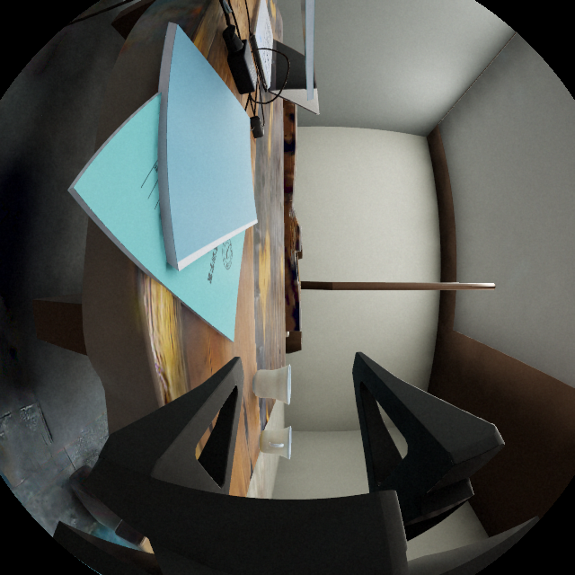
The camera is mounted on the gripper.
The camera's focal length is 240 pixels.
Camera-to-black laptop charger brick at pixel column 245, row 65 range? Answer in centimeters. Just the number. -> 24.4
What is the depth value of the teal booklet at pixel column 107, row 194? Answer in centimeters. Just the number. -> 9.1
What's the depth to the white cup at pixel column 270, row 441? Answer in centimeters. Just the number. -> 47.1
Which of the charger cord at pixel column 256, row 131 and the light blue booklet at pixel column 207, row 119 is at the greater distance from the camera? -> charger cord
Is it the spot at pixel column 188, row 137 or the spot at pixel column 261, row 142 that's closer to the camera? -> spot at pixel column 188, row 137
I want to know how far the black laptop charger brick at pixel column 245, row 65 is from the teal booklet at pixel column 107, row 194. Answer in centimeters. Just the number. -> 33.1
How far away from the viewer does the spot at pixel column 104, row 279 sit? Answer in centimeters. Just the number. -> 14.6
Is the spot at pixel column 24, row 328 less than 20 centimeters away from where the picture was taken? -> No.
